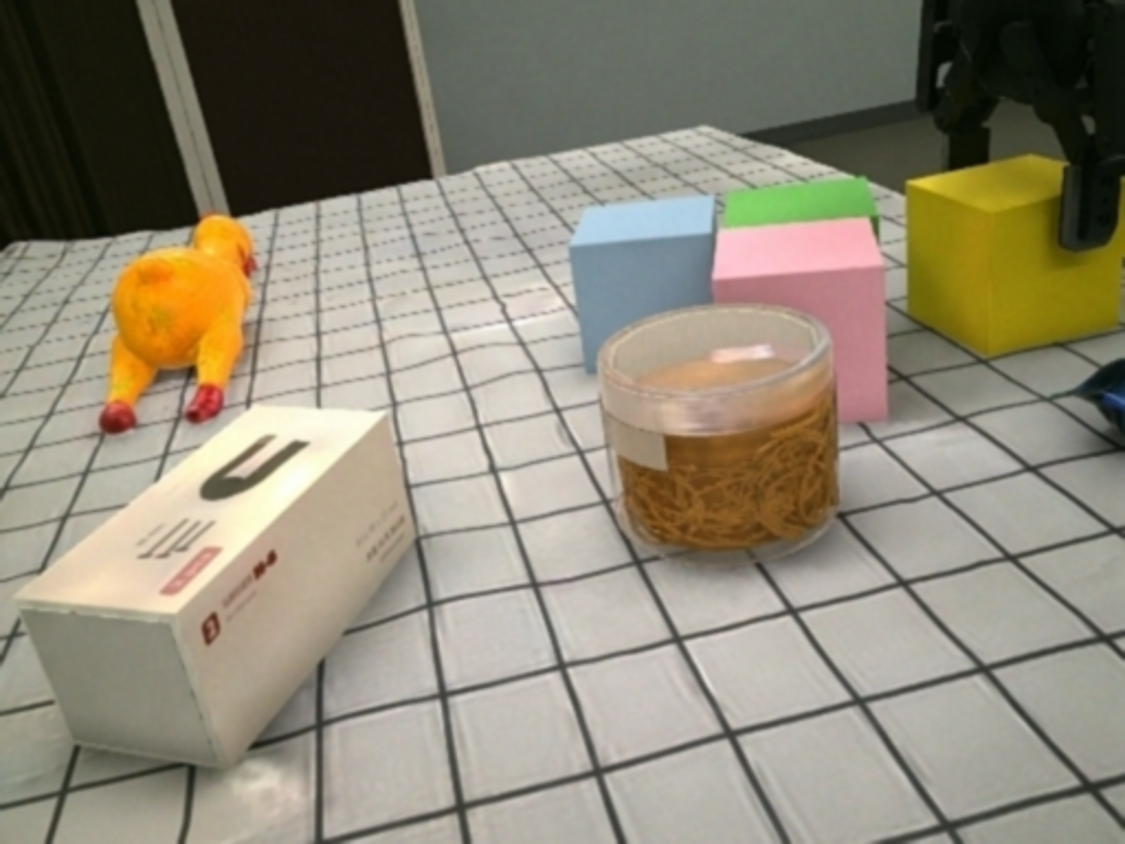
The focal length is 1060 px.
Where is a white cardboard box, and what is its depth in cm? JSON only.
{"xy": [161, 631], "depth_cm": 29.2}
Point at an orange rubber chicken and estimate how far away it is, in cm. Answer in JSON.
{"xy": [154, 306], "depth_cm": 61.0}
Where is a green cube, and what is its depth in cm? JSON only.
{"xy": [781, 205], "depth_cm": 51.8}
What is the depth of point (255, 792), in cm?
30.4
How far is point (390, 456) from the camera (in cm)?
39.4
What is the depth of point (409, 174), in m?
1.73
